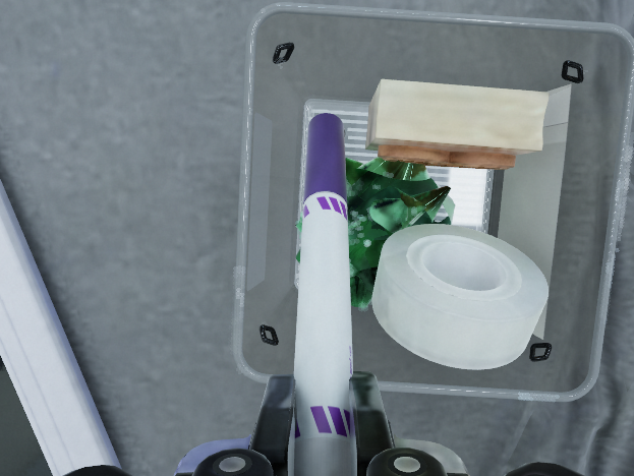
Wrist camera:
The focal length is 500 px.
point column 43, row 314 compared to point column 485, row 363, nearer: point column 485, row 363
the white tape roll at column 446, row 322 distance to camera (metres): 0.138
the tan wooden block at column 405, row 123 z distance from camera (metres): 0.151
